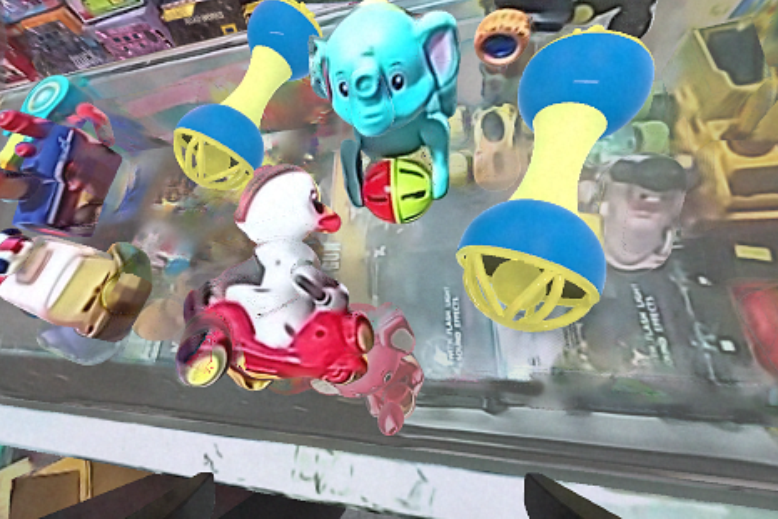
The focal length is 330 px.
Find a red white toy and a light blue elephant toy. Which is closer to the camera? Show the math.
Red white toy: pixel (287, 302), depth ≈ 17.5 cm
Light blue elephant toy: pixel (391, 79), depth ≈ 12.9 cm
Comparison: 12.9 < 17.5
Closer to the camera: light blue elephant toy
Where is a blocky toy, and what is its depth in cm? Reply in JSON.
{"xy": [104, 289], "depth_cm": 21.7}
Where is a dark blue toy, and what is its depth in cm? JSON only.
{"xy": [62, 157], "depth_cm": 26.7}
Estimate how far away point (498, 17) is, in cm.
21.8
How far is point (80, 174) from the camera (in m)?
0.28
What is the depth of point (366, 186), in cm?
19.0
